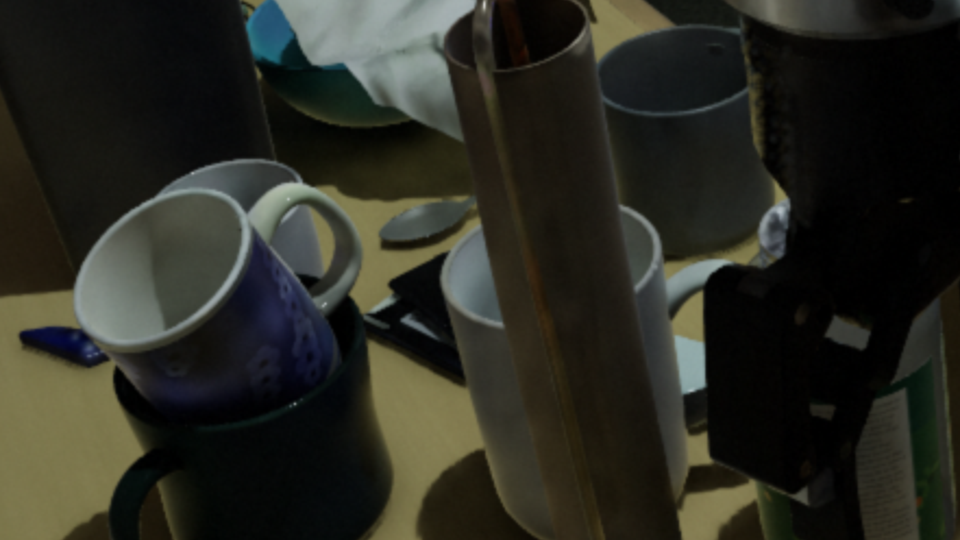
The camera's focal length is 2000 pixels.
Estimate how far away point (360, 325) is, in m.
0.841
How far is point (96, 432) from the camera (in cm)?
94.8
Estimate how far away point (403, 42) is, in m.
1.058
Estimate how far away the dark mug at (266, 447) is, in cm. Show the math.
Actual size ≈ 11.4 cm
Endpoints: (122, 478), (380, 423)
Size in the image = √((380 - 122)² + (478 - 423)²) = 264 px
Depth = focal length × actual size / size in the image = 2000 × 11.4 / 264 = 86.4 cm
